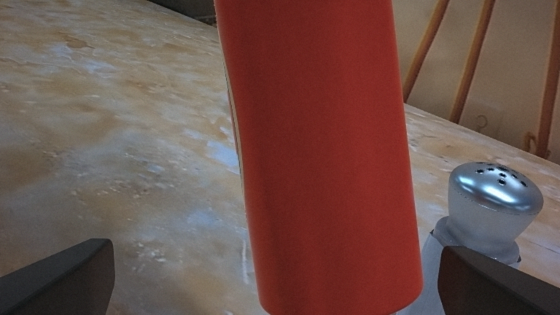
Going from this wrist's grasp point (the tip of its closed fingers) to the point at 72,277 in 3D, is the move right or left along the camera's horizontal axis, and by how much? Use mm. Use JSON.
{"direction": "left", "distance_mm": 33}

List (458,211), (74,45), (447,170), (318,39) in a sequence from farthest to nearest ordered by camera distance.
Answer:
(74,45) → (447,170) → (458,211) → (318,39)

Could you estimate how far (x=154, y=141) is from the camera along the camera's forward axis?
410mm

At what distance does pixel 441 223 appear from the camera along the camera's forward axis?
0.24 m

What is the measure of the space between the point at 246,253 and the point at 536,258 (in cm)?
19.2

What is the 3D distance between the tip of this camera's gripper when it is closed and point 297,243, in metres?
0.02

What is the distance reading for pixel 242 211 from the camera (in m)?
0.34

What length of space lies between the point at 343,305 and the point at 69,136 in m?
0.32

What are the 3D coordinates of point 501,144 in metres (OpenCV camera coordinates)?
(0.229, -0.014, 0.542)

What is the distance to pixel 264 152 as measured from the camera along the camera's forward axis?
5.03 inches

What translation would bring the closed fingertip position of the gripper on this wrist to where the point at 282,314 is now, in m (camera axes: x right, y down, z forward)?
(0.001, 0.017, 0.025)

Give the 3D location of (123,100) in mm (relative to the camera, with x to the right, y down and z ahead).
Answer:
(-142, -51, 477)

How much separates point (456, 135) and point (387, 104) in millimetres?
446

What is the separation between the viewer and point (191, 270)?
27.2 cm

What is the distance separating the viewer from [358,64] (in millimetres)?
122

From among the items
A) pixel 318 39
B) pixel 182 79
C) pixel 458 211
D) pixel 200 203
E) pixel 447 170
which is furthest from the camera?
pixel 182 79

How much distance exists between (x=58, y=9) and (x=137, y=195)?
55.4cm

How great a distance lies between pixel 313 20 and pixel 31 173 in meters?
0.28

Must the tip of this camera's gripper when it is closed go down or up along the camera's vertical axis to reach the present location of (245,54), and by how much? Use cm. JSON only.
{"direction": "up", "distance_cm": 4.8}

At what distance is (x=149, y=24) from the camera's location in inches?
30.66

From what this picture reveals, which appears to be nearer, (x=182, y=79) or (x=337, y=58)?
(x=337, y=58)

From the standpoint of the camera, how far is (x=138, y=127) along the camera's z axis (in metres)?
0.43

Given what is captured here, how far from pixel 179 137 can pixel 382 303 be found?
0.32 m

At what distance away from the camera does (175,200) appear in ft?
1.10

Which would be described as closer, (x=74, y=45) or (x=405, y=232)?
(x=405, y=232)

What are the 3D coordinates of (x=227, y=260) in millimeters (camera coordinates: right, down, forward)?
(-29, 56, 285)
